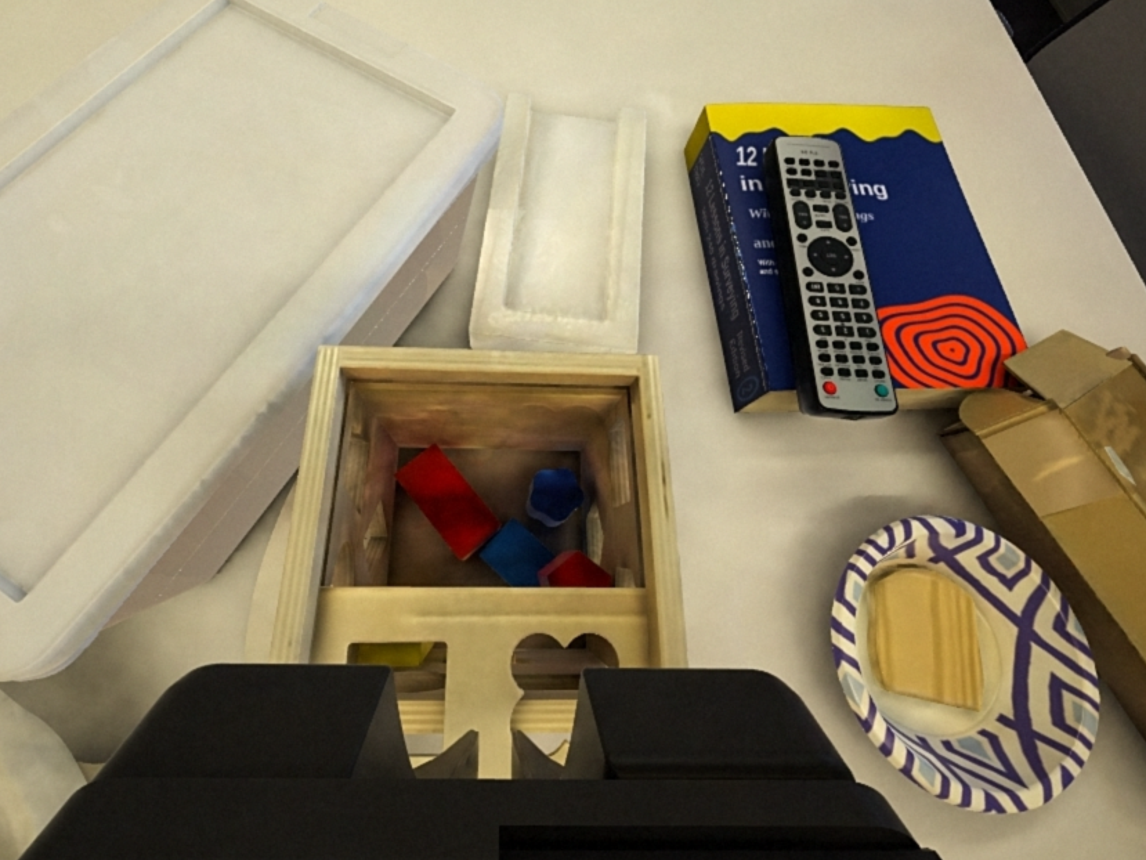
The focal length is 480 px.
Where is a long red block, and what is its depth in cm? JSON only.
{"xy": [448, 497], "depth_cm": 27.5}
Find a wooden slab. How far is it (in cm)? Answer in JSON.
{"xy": [926, 636], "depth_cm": 29.4}
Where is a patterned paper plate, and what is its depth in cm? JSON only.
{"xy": [1025, 667], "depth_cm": 28.8}
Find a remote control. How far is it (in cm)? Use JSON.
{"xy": [825, 266], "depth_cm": 30.3}
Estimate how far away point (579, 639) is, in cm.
28.6
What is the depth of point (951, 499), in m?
0.333
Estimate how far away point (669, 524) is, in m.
0.177
